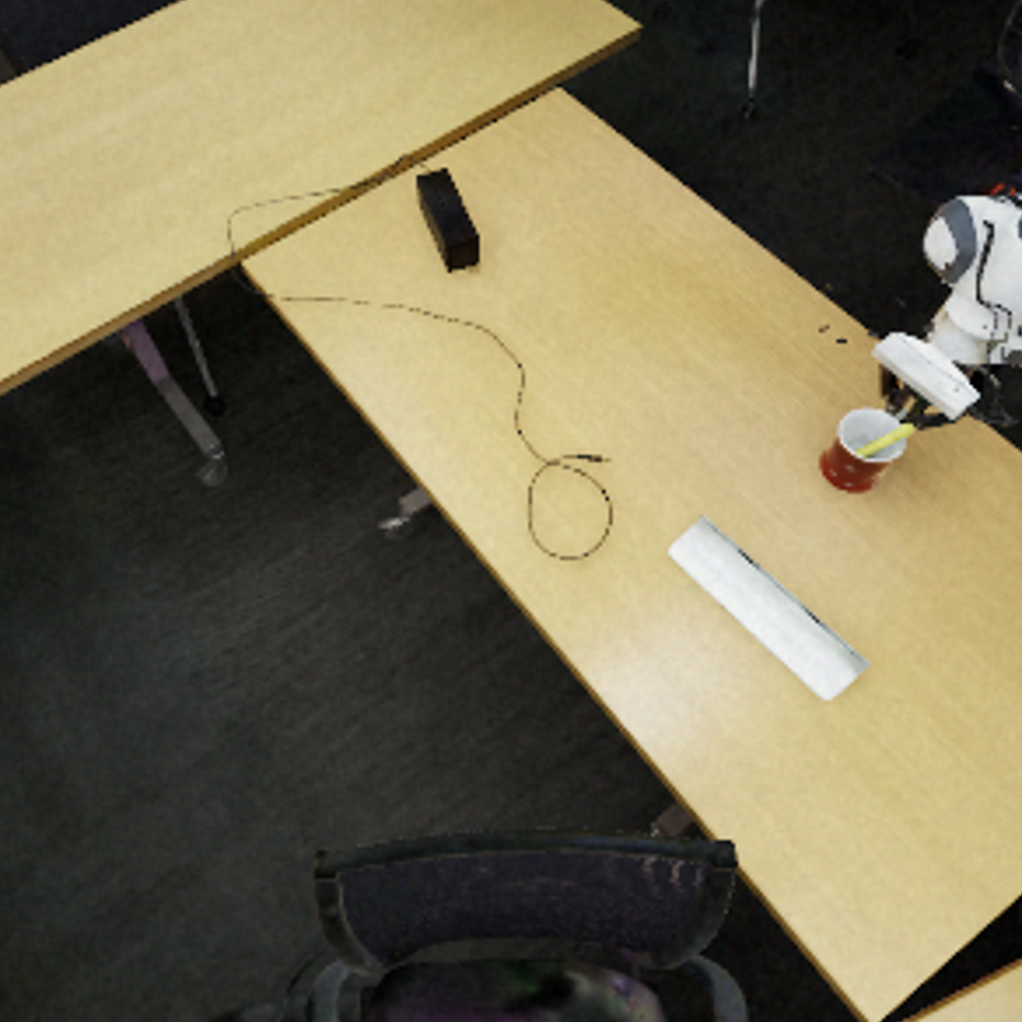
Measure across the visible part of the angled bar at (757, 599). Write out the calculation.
Real size ≈ 29.8 cm
Endpoints: (686, 532), (846, 683)
Size in pixels = √((846 − 686)² + (683 − 532)²) = 220 px
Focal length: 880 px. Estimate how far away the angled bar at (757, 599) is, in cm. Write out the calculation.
Depth = focal length × real size ÷ size in pixels = 880 × 29.8 ÷ 220 = 119.2 cm
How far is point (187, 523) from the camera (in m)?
2.261
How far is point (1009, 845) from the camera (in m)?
1.101
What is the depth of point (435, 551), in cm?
216.9
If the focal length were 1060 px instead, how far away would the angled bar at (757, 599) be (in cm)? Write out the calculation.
Depth = focal length × real size ÷ size in pixels = 1060 × 29.8 ÷ 220 = 143.6 cm
